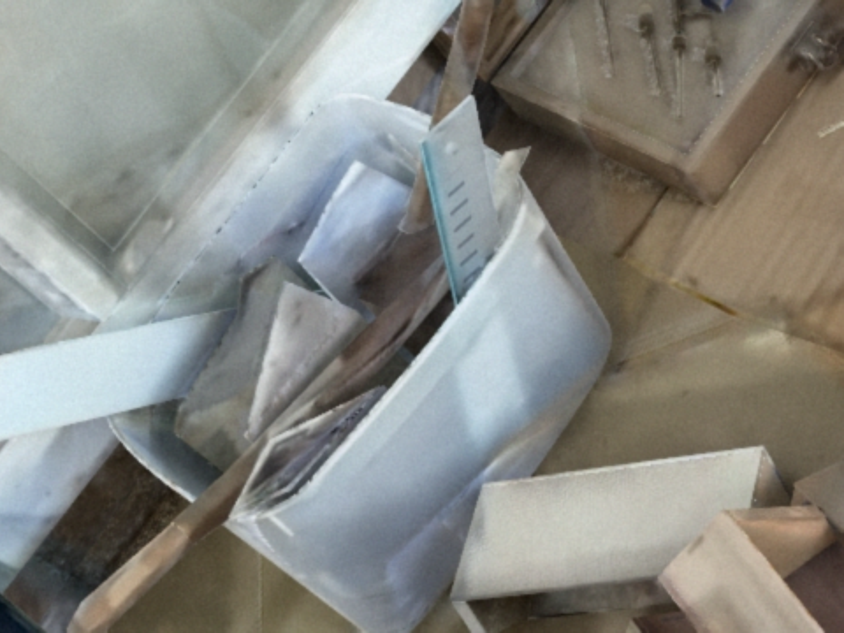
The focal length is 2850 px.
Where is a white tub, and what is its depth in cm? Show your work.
Pixel: (435, 440)
Edge pixels: (312, 593), (557, 239)
Size in the image = sqrt((557 - 312)**2 + (593 - 239)**2) = 431 px
Physical size ~ 16.9 cm
Distance from the camera = focal length * physical size / size in the image = 2850 * 16.9 / 431 = 111.8 cm
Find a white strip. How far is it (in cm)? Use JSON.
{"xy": [27, 373], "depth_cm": 110.9}
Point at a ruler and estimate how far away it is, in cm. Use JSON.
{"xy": [449, 150], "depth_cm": 103.5}
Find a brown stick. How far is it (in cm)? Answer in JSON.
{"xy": [139, 575], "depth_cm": 105.3}
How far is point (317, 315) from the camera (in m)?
1.15
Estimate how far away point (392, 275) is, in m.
1.18
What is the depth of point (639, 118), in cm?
122.4
